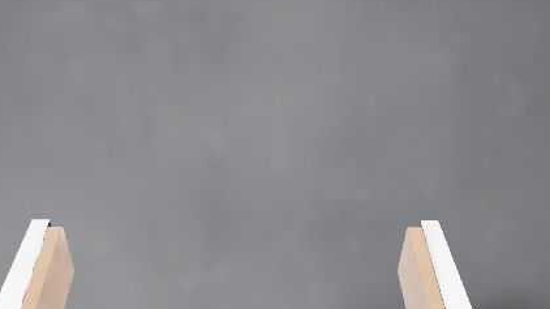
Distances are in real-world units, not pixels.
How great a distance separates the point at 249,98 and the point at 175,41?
162 mm

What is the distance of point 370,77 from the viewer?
3.664 feet

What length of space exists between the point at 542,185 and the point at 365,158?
1.041ft

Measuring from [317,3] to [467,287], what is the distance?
0.56 meters

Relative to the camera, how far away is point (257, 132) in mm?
1107

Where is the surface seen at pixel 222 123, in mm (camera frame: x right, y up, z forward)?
(-92, 54, 1103)

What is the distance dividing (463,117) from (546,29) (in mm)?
213

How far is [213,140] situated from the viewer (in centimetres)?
110.3

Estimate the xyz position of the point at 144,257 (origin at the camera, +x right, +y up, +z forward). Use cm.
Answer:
(-22.8, -17.9, 110.1)

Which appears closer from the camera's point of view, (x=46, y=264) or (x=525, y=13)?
(x=46, y=264)

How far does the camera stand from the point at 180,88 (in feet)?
3.60

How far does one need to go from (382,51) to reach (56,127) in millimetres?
578

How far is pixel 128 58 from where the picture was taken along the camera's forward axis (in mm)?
1090

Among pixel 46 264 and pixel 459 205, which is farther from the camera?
pixel 459 205

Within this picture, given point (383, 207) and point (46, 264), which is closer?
point (46, 264)

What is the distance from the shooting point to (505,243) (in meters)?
1.14

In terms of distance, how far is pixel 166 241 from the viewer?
1103 mm

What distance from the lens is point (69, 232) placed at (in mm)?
1092

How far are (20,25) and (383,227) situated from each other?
0.72 metres

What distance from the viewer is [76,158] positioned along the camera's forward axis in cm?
108.9

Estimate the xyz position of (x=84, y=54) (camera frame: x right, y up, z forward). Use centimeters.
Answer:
(-32.8, 17.2, 108.5)
